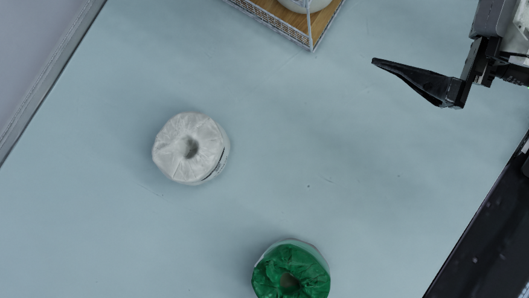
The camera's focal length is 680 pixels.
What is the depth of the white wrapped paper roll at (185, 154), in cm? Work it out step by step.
Physical span ≈ 11.1 cm
Edge pixels: (165, 175), (217, 123)
Span in pixels = √((217 - 165)² + (175 - 123)²) = 74 px
Depth = focal length × physical span / span in pixels = 680 × 11.1 / 74 = 102.0 cm
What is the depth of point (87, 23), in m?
1.177
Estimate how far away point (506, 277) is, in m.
1.078
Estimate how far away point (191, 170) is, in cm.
101.8
